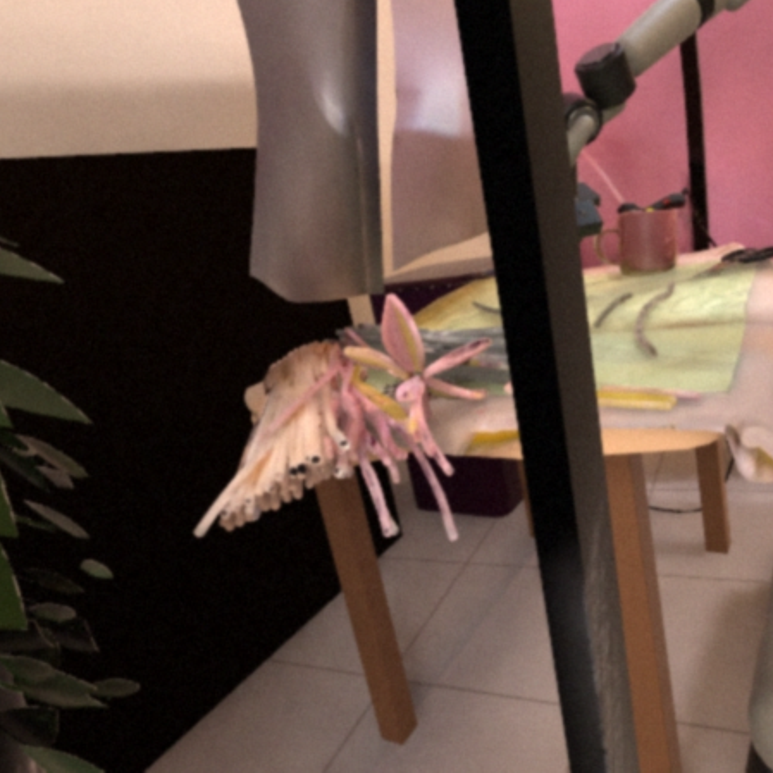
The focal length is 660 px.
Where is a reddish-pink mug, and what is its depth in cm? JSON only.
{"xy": [639, 245], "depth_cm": 97.4}
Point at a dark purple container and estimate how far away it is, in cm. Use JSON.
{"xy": [408, 281], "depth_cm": 127.6}
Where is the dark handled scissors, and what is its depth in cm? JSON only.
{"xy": [748, 255], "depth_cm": 94.1}
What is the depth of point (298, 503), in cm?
111.2
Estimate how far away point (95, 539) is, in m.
0.819
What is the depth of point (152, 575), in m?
0.882
